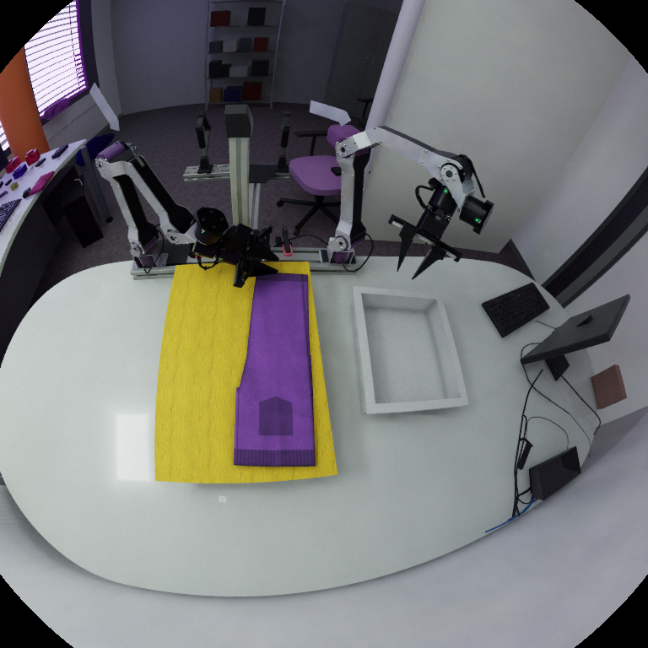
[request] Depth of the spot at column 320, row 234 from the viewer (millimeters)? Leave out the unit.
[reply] 2018
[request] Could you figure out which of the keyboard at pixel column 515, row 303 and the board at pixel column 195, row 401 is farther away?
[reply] keyboard
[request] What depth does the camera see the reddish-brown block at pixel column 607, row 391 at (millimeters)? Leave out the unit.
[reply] 760
